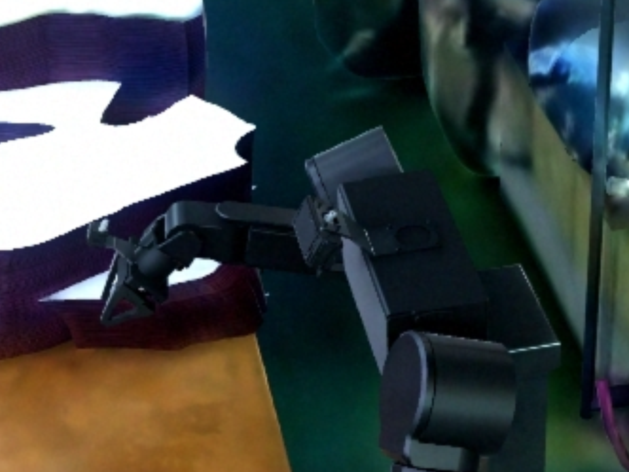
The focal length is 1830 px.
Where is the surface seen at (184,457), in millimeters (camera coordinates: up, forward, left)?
(-311, 2602, 182)

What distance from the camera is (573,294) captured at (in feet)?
12.849

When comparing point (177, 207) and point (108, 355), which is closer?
point (177, 207)

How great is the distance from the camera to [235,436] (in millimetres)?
2632

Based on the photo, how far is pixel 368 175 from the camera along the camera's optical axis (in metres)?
2.163

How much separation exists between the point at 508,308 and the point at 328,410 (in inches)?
68.61

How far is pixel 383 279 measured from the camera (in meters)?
1.971

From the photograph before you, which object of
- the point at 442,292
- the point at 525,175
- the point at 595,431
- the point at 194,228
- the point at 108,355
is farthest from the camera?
the point at 525,175

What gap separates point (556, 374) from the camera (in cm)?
387.4

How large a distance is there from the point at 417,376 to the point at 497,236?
2467 mm

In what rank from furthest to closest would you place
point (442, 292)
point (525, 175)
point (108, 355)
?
point (525, 175), point (108, 355), point (442, 292)

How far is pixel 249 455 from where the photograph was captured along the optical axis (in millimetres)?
2598

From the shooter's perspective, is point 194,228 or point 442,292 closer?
point 442,292

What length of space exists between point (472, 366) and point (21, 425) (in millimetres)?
1012

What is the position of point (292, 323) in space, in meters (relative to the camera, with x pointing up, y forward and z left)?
(-0.192, 4.058, 0.048)

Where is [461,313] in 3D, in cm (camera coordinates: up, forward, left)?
(-8.2, 193.5, -15.5)

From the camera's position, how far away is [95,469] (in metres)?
2.592

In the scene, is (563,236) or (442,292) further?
(563,236)

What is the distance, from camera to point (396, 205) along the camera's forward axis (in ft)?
6.833

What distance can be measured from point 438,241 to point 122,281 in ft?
2.137

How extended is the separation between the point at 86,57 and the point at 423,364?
1460mm

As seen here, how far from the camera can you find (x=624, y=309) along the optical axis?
367.2 centimetres

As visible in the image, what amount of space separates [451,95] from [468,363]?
2504 millimetres
